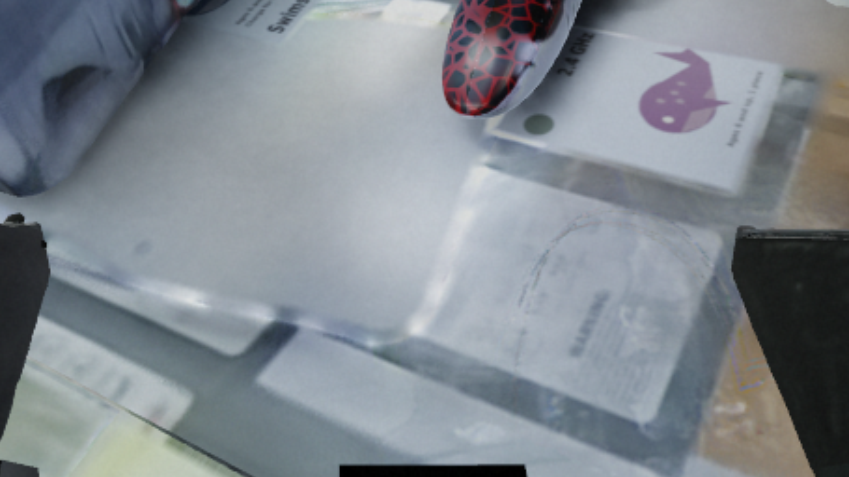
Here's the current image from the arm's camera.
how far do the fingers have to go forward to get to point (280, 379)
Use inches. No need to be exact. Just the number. 8
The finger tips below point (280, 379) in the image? no
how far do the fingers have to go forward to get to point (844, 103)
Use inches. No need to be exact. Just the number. 11
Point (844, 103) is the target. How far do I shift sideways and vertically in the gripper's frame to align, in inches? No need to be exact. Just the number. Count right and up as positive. (8, -2)
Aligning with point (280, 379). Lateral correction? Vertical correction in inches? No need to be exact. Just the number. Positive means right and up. (-1, -6)
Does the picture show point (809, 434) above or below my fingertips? below
